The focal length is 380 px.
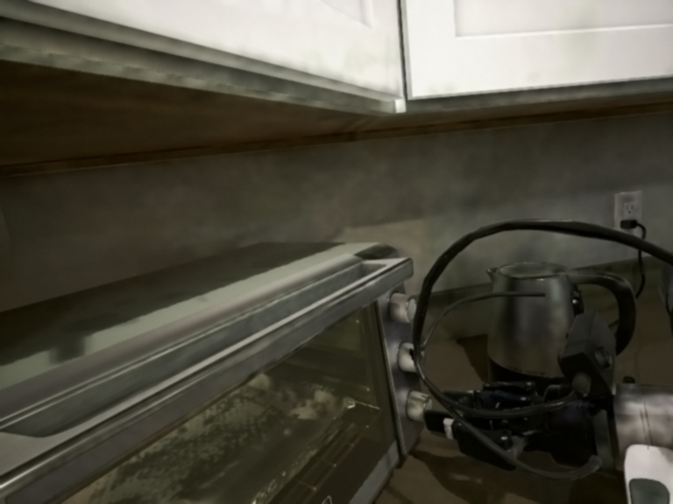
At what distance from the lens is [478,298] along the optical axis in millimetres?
376

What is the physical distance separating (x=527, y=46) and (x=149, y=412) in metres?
0.498

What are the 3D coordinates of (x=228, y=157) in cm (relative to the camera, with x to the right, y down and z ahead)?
(-19.8, -17.2, 68.5)

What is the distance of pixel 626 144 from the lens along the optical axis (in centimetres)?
82.0

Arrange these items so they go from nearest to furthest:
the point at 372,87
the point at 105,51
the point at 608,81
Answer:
1. the point at 105,51
2. the point at 372,87
3. the point at 608,81

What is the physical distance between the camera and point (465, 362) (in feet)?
2.316

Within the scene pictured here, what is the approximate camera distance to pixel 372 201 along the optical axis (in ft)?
2.445

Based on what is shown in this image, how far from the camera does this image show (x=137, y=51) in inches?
7.62

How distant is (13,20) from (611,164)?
99.8 centimetres

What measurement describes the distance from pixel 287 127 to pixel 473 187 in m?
0.422

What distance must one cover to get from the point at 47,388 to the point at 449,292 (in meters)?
0.709

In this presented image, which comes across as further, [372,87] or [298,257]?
[298,257]

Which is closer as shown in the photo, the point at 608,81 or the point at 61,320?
the point at 61,320

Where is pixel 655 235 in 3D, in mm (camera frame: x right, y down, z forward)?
(742, -38, 874)

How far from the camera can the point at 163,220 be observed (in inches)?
26.95

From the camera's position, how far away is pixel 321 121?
53.5cm

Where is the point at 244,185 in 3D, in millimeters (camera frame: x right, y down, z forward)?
(-170, -123, 698)

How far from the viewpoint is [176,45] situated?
0.197m

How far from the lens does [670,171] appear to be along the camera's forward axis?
2.794 feet

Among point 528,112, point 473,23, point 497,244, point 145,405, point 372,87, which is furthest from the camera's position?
point 497,244

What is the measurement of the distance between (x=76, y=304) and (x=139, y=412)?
0.241 metres

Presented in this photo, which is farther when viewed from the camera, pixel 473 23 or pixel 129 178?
pixel 129 178

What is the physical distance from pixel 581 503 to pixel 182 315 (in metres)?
0.449
